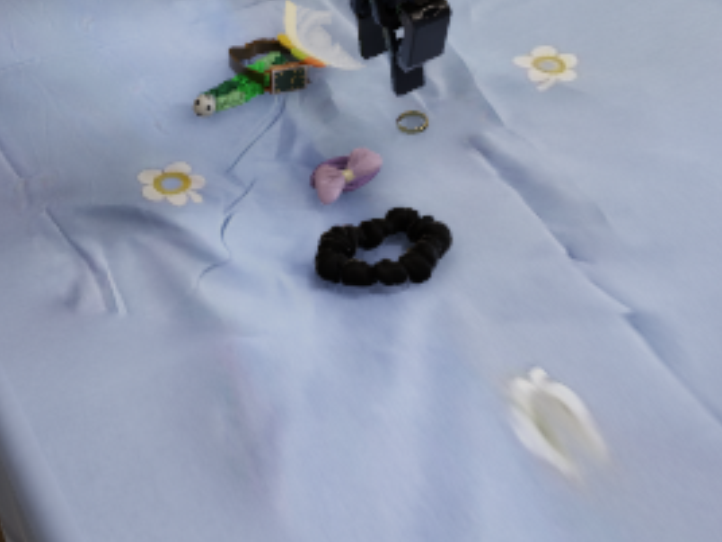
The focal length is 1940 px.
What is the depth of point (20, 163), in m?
1.412
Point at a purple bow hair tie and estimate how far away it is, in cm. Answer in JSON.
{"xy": [338, 179], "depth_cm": 134.5}
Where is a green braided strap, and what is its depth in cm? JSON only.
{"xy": [224, 93], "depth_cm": 144.8}
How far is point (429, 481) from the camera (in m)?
1.161
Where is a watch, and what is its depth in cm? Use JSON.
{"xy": [292, 71], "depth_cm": 144.2}
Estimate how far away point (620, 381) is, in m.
1.198
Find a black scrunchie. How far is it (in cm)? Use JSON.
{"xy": [346, 238], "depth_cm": 129.1}
